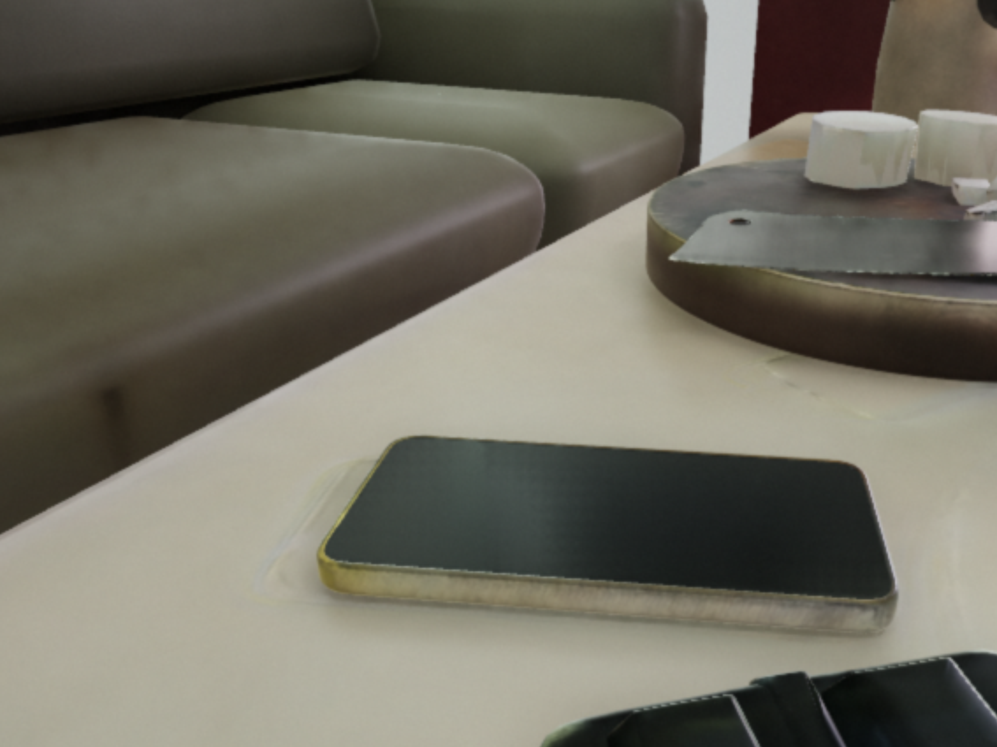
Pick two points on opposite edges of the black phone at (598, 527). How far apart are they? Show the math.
Physical size ≈ 16.3 cm
Endpoints: (344, 508), (887, 549)
Size in pixels = √((887 − 344)² + (549 − 508)²) = 545 px
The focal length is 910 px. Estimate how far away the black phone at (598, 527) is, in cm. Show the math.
Depth = focal length × physical size / size in pixels = 910 × 16.3 / 545 = 27.2 cm
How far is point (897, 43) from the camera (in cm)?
91.8
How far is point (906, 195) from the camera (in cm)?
55.3
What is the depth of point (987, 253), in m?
0.423
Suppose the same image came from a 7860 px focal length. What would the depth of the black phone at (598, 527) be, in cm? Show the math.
Depth = focal length × physical size / size in pixels = 7860 × 16.3 / 545 = 235.1 cm
